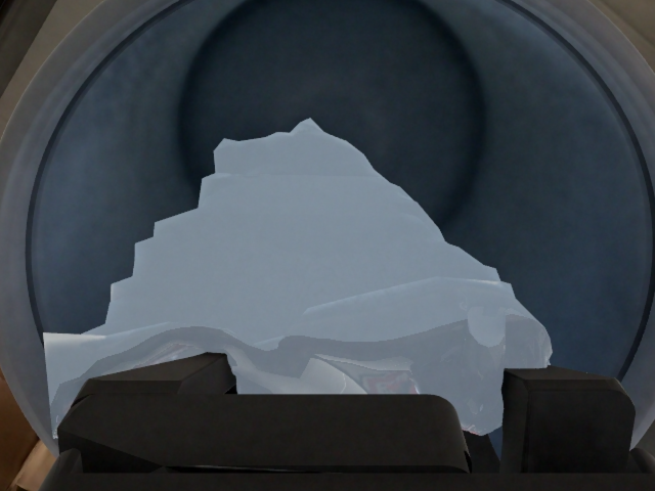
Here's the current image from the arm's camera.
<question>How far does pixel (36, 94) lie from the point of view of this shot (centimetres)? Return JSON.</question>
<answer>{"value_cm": 25.8}</answer>
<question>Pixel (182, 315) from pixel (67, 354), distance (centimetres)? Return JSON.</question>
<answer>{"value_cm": 6.9}</answer>
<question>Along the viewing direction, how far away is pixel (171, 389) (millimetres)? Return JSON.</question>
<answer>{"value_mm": 142}</answer>
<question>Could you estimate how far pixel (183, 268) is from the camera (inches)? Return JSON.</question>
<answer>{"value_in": 11.8}</answer>
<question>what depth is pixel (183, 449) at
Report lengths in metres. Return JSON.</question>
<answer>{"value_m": 0.131}</answer>
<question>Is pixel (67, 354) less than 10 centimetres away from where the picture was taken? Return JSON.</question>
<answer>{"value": false}</answer>
